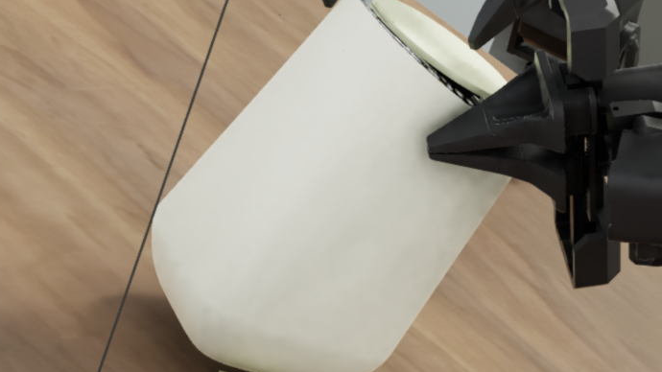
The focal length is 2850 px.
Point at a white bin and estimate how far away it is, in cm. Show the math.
Location: (303, 257)
Opposite edges: (207, 355), (476, 52)
Span in pixels = √((476 - 207)² + (355 - 52)²) = 405 px
Real span ≈ 22.8 cm
Depth = focal length · real span / span in pixels = 2850 · 22.8 / 405 = 160.4 cm
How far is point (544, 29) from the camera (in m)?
2.034
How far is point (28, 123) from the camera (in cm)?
184.5
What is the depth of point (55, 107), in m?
1.878
